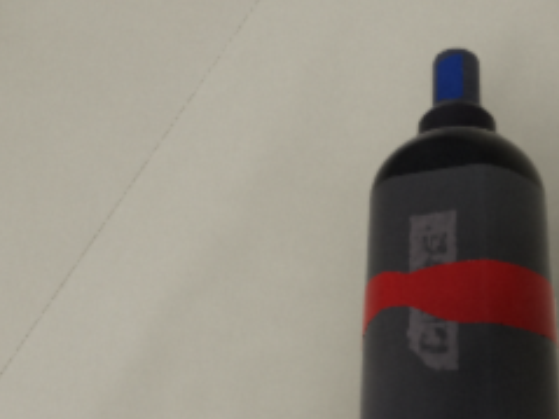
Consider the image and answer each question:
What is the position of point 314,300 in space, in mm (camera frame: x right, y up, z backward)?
(12, -26, -178)

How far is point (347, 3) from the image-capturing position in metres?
0.217

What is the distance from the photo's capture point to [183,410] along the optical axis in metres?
0.182

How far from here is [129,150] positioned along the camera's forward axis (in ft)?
0.760

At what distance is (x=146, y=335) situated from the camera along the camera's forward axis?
0.650 ft

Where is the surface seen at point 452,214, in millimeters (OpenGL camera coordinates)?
(29, -1, -101)

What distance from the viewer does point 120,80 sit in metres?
0.248

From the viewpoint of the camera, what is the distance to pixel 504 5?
19.0 centimetres

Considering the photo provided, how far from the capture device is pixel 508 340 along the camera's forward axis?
3.50 inches

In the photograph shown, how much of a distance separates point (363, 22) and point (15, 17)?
150 mm

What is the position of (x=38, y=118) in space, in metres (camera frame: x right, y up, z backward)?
(-0.080, 0.031, -0.258)

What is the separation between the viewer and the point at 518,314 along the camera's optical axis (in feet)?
0.299

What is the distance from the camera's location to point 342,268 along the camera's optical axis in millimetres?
178
